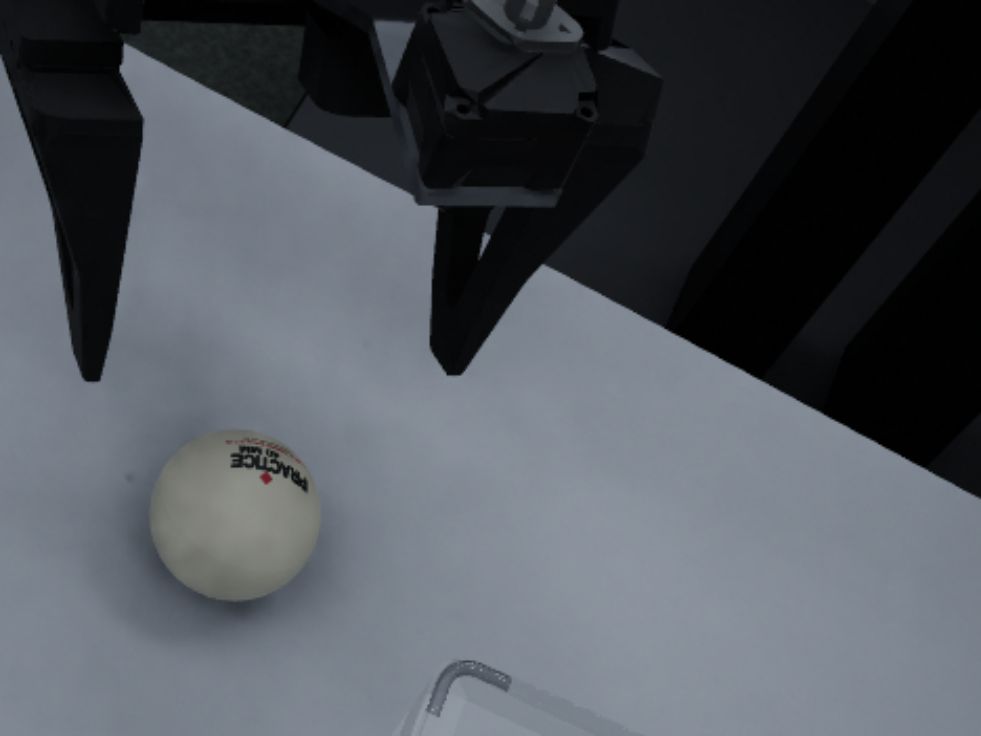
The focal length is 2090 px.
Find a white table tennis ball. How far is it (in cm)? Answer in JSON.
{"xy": [267, 512], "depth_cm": 47.2}
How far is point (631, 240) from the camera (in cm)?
114.2
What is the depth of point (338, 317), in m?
0.554
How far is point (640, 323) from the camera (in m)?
0.578
